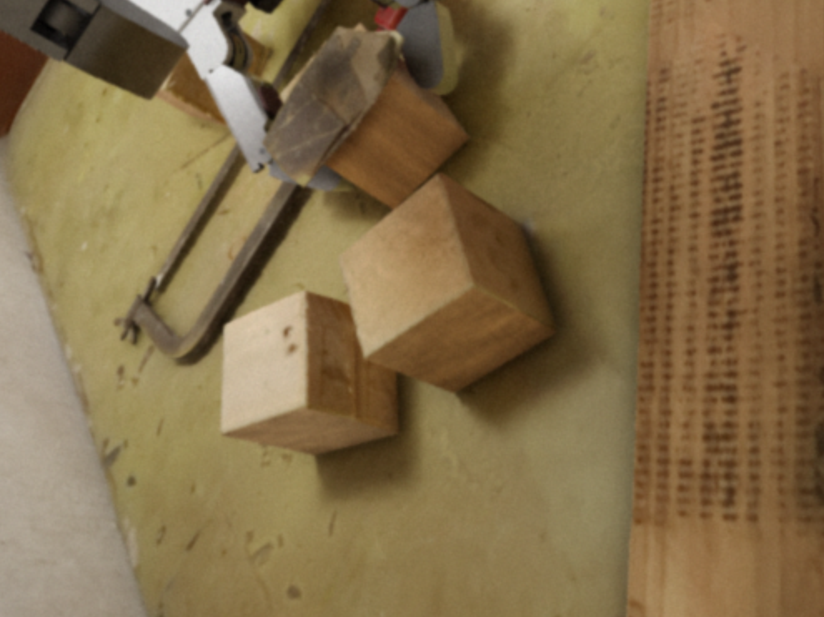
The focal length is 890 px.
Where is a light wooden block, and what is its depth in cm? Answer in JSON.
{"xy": [402, 280], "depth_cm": 47.6}
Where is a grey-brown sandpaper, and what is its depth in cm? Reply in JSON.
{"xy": [332, 100], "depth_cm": 56.4}
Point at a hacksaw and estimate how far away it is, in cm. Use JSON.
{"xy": [283, 198], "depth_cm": 68.1}
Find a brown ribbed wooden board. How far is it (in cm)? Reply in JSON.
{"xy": [723, 449], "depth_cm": 39.6}
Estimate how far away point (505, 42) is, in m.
0.590
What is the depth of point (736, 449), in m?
0.392
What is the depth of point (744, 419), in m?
0.393
